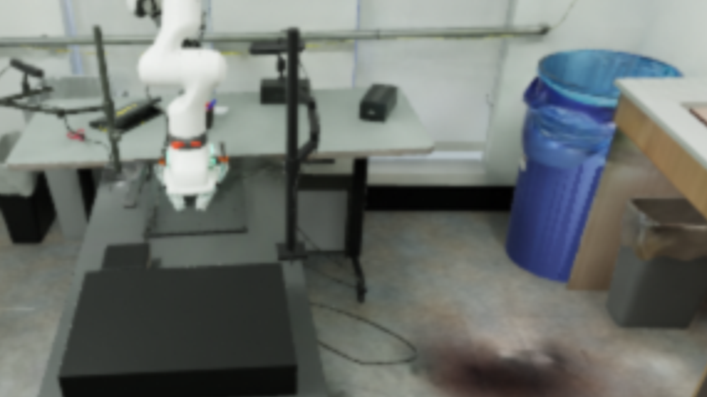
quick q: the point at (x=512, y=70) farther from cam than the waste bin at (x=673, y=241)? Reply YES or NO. YES
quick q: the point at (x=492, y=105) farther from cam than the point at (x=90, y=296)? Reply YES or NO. YES
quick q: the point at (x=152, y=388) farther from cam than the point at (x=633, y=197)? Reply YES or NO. NO
